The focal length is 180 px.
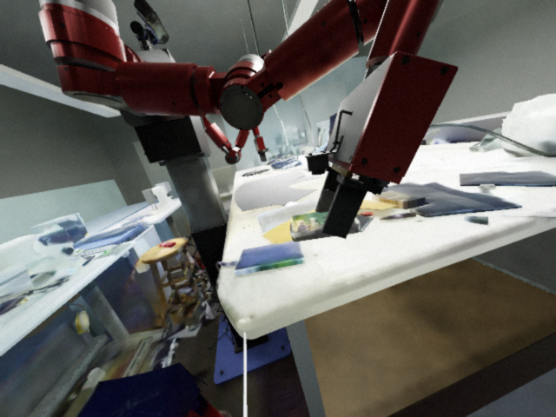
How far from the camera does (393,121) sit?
0.132m

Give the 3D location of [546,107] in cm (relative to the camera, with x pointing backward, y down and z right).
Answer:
(-54.1, -30.8, 81.8)

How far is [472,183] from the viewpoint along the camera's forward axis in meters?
0.465

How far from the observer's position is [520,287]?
846mm

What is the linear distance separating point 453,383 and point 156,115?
1314mm

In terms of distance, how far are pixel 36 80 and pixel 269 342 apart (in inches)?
78.31

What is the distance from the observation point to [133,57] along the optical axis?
39.3 cm

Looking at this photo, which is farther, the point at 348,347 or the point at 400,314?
the point at 400,314

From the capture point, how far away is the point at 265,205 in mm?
695

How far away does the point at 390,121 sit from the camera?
0.433 ft

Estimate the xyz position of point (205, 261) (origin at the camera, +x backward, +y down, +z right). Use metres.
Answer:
(-0.834, 0.246, -0.340)

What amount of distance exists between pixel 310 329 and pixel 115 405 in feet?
2.390

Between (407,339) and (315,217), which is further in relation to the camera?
(407,339)

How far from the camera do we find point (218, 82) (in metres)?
0.317

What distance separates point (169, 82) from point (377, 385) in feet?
3.460

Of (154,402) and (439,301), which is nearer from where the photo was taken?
(154,402)

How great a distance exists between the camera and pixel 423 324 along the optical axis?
2.575ft
